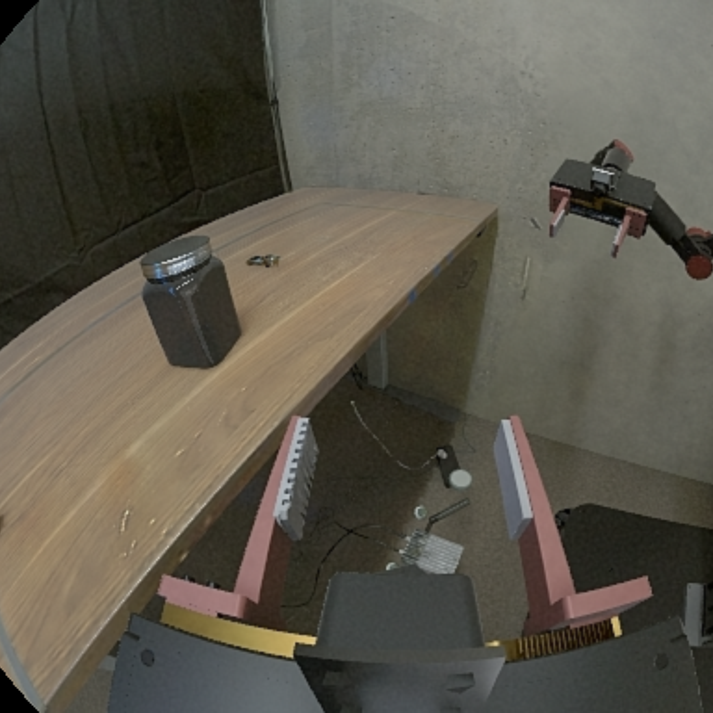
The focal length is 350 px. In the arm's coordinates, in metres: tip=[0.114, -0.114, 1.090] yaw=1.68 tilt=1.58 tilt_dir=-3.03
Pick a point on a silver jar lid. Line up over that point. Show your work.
Silver jar lid: at (175, 255)
Where the gripper would land: (405, 651)
Offset right in the image ≈ -0.230 m
Offset up in the image ≈ 0.204 m
Image right, in the arm's axes = (cos(yaw), sin(yaw)) = (cos(1.68), sin(1.68)) = (-0.109, 0.994)
Image up, in the arm's axes = (-sin(yaw), cos(yaw)) = (-0.994, -0.109)
Move = offset right * image right + offset up * image up = -0.230 * (-0.109, 0.994) + 0.204 * (-0.994, -0.109) = (-0.178, -0.251) m
Goal = tip + move = (0.114, -0.114) + (-0.178, -0.251) = (-0.064, -0.365) m
Distance to move = sqrt((-0.178)^2 + (-0.251)^2) = 0.308 m
Already lined up (within 0.02 m)? 0.308 >= 0.02, so no
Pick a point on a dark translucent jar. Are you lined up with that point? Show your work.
Dark translucent jar: at (184, 299)
Where the gripper would land: (405, 651)
Offset right in the image ≈ -0.219 m
Offset up in the image ≈ 0.185 m
Image right, in the arm's axes = (cos(yaw), sin(yaw)) = (cos(1.68), sin(1.68)) = (-0.109, 0.994)
Image up, in the arm's axes = (-sin(yaw), cos(yaw)) = (-0.994, -0.109)
Move = offset right * image right + offset up * image up = -0.219 * (-0.109, 0.994) + 0.185 * (-0.994, -0.109) = (-0.160, -0.238) m
Goal = tip + move = (0.114, -0.114) + (-0.160, -0.238) = (-0.046, -0.352) m
Distance to move = sqrt((-0.160)^2 + (-0.238)^2) = 0.287 m
Lined up (within 0.02 m)? 0.287 >= 0.02, so no
